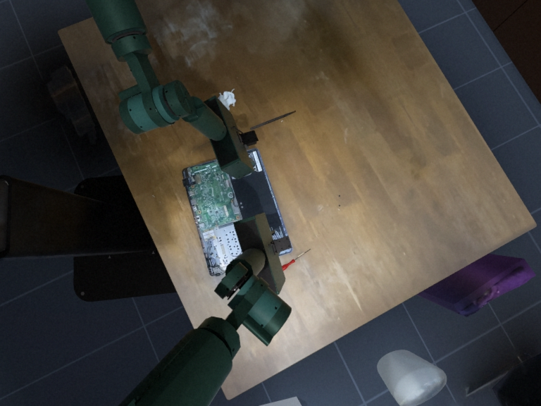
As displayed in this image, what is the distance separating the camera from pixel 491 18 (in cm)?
158.6

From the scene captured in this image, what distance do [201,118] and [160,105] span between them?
0.225 ft

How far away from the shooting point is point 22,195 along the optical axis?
19.35 inches

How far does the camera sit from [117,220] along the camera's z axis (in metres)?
0.81

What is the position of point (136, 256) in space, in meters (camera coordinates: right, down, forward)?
(-0.498, 0.197, 1.029)

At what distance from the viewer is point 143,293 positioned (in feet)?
3.35

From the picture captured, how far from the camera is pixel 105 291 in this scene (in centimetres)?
101.8

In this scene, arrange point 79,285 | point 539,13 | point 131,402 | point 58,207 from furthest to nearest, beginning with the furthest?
point 539,13
point 79,285
point 58,207
point 131,402

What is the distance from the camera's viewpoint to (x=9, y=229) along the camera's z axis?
461mm

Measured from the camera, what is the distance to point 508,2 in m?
1.48

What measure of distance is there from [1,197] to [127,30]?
13.70 inches

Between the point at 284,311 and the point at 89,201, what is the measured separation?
0.59 meters

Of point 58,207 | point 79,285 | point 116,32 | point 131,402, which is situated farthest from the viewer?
point 79,285

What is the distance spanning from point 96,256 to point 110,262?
0.06 m

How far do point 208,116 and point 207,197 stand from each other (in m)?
0.31

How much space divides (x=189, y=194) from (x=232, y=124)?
0.25 metres

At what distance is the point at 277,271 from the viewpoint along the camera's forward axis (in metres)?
0.54

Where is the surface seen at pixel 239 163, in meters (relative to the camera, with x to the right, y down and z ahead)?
(-0.059, -0.076, 0.532)

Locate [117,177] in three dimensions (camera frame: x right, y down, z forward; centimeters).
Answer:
(-59.5, -10.0, 108.3)

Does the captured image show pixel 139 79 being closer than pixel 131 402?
No

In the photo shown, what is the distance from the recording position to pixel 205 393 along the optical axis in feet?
0.78

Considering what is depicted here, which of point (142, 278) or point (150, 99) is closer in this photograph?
point (150, 99)

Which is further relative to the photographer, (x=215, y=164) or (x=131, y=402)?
(x=215, y=164)
